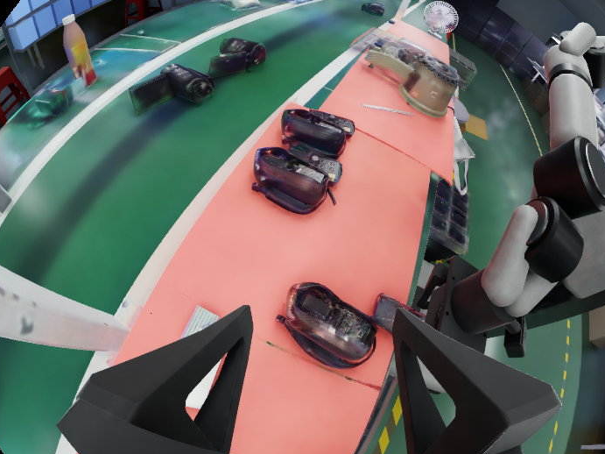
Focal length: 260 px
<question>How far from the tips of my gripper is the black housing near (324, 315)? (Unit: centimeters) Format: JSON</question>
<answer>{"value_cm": 16.5}</answer>
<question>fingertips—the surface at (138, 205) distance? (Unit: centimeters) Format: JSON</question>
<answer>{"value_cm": 34.7}</answer>
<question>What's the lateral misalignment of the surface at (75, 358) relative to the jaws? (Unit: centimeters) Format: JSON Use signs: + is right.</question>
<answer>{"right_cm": -31.7}</answer>
